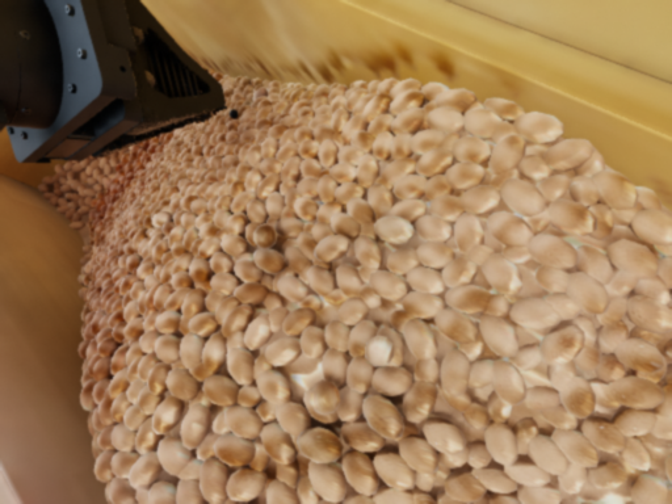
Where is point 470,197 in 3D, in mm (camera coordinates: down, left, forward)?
(-21, -52, 132)

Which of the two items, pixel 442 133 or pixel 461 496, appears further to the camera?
pixel 442 133

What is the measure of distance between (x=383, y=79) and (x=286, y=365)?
0.152 metres

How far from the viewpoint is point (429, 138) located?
0.146 meters

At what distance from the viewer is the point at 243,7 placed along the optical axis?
216mm

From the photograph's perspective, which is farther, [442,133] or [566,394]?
[442,133]

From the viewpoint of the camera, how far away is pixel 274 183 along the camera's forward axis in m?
0.189

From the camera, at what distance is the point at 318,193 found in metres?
0.172

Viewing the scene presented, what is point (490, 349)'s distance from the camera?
0.434 ft

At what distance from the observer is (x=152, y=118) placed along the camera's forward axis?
0.164 metres

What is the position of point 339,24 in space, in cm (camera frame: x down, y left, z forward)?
(-11.1, -0.2, 16.7)

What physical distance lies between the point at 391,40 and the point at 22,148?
7.58 inches

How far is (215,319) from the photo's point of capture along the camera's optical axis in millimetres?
157

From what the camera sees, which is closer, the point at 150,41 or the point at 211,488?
the point at 211,488

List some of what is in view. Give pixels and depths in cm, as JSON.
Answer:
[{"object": "tan oval bean", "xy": [387, 226], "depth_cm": 13.9}]

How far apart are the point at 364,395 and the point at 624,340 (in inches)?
3.76

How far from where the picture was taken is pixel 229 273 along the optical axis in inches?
6.73

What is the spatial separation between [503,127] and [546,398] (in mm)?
104
